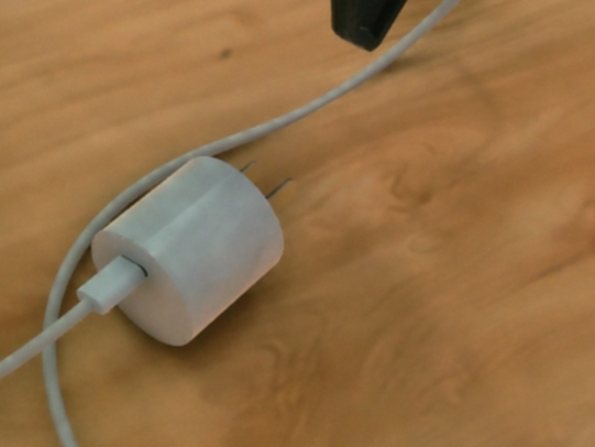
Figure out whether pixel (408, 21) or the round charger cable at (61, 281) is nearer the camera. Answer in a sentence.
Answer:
Of the round charger cable at (61, 281) and pixel (408, 21), the lower depth value goes to the round charger cable at (61, 281).
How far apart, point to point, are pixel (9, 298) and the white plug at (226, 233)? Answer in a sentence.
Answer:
The distance of pixel (9, 298) from the white plug at (226, 233) is about 2.4 in.
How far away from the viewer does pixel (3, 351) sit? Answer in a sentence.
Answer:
The estimated depth of pixel (3, 351) from the camera is 15.0 in.
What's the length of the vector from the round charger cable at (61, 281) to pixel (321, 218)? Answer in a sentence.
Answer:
Pixel (321, 218) lies at a distance from the round charger cable at (61, 281) of about 2.9 in.
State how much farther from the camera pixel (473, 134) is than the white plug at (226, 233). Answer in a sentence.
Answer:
From the camera, pixel (473, 134) is more distant than the white plug at (226, 233) by 2.7 in.
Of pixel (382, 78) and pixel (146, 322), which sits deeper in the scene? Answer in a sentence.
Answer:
Of pixel (382, 78) and pixel (146, 322), the camera is farther from pixel (382, 78).
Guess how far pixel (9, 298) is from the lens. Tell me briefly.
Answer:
From the lens, pixel (9, 298) is about 15.4 in away.
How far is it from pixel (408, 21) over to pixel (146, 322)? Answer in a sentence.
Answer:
The segment joining pixel (408, 21) and pixel (146, 322) has a length of 5.4 in.
